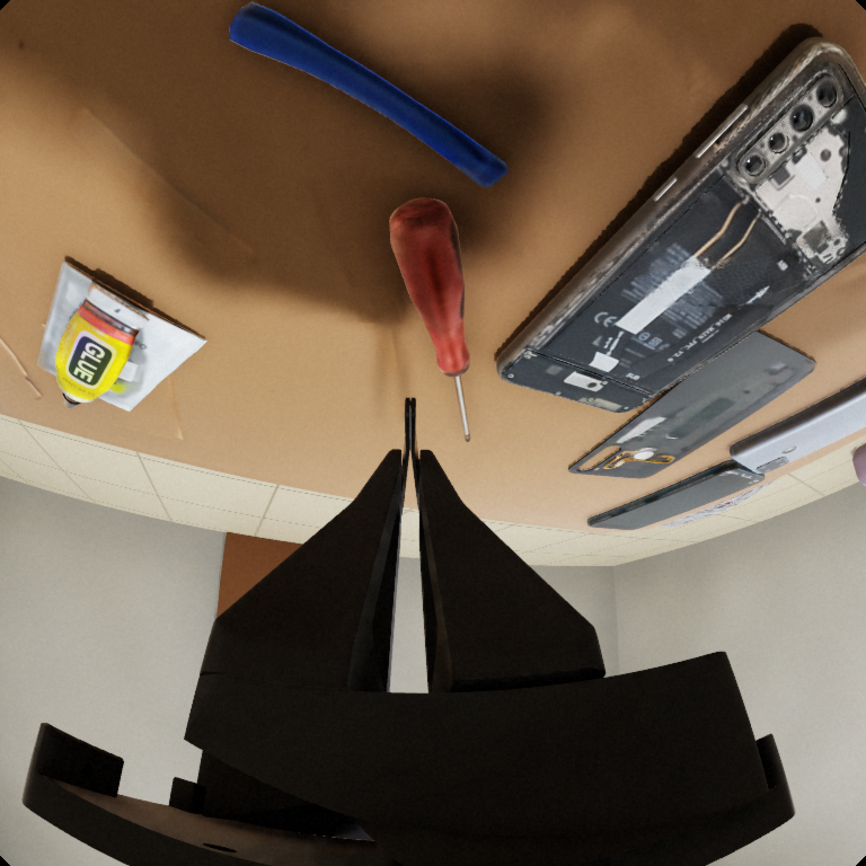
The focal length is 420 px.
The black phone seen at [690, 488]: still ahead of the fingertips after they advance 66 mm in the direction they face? yes
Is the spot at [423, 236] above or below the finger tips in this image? above
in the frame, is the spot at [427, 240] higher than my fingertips yes
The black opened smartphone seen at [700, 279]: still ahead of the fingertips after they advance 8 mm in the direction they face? yes
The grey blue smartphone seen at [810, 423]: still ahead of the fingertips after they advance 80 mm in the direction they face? no
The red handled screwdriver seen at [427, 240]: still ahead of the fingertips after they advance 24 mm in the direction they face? no
